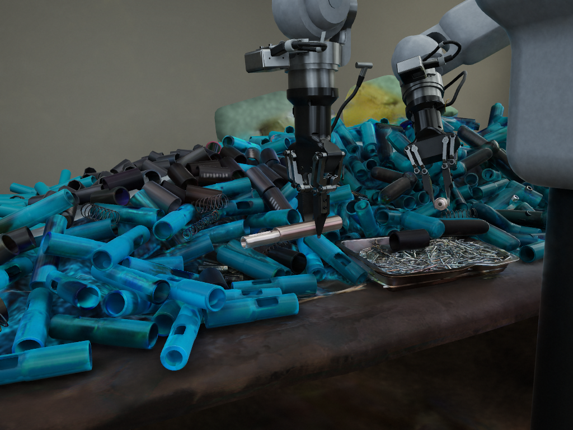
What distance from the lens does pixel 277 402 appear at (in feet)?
4.974

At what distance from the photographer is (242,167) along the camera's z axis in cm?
94.8

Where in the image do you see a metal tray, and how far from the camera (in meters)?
(379, 275), 0.702 meters

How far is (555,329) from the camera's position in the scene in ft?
1.646

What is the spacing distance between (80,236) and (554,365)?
2.034ft

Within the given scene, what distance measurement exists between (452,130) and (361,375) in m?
0.933

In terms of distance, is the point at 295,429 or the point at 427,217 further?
the point at 295,429

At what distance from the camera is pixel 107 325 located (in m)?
0.529

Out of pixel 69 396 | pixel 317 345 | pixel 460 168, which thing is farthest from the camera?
pixel 460 168

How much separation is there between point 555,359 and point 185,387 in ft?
1.271

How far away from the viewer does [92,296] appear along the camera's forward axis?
0.574 m

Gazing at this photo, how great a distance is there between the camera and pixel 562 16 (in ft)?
1.360

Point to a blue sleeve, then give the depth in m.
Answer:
(267, 309), 0.598 m

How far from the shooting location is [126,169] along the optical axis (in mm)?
1151

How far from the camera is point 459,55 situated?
34.36 inches

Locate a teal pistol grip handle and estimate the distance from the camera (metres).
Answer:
(472, 229), 0.865 metres

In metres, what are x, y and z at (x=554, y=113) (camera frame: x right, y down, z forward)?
(0.243, -0.092, 0.439)

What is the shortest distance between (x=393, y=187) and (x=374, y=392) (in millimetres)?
868

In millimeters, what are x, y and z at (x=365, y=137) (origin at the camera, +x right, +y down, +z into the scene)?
(185, -181, 1132)

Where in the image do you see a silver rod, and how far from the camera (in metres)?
[272, 235], 0.627 metres

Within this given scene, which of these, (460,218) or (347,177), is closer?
(460,218)
